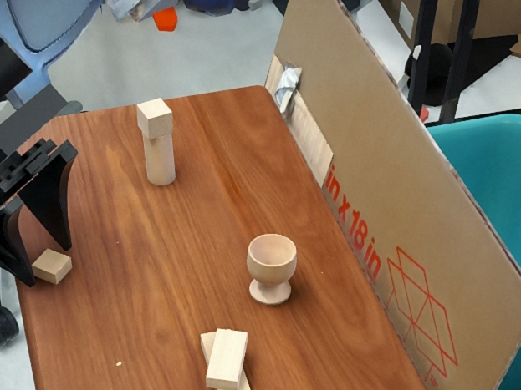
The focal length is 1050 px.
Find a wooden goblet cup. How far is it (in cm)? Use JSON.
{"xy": [269, 268], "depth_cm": 100.2}
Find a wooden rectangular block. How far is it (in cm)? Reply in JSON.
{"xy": [225, 368], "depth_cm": 94.4}
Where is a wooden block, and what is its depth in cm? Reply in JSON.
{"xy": [47, 270], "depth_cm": 105.6}
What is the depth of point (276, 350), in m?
0.999
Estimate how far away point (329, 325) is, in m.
1.022
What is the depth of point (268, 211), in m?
1.145
